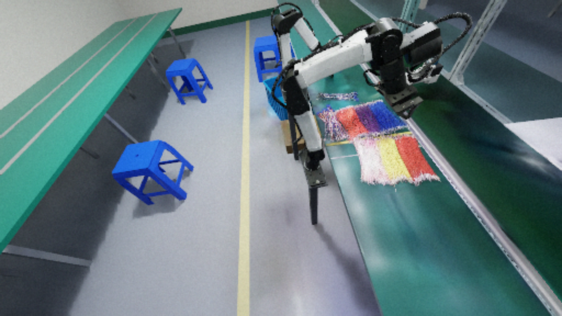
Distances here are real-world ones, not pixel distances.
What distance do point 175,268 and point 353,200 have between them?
4.537 feet

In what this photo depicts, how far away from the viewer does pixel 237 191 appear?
1697 mm

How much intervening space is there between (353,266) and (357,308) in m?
0.22

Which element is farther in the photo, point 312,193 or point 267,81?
point 267,81

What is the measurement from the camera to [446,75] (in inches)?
43.79

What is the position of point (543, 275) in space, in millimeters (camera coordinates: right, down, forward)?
(746, 335, 540)

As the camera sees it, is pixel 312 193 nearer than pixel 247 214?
Yes

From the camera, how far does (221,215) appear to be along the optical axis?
1.58 meters

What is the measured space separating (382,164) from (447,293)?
0.46 m

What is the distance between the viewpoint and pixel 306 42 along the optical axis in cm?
102.8

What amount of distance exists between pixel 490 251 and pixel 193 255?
159.9 cm

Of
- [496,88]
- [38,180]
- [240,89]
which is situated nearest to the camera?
[496,88]

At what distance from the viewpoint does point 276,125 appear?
2149mm

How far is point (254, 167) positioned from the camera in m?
1.83

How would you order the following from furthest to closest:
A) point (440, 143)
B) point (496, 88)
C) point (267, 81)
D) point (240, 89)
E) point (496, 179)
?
point (240, 89) → point (267, 81) → point (496, 88) → point (440, 143) → point (496, 179)

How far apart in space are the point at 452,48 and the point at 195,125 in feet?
8.17

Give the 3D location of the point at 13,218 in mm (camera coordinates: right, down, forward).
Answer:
(-1334, 304, 950)

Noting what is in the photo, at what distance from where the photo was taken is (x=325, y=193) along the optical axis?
1562 millimetres

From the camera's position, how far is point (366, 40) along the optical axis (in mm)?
414

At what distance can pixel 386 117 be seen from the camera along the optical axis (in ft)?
3.22

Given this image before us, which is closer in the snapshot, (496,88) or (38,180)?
(496,88)

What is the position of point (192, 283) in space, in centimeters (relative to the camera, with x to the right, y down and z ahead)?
(-60.5, 86.1, 130.3)

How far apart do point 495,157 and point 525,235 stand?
31.9 cm
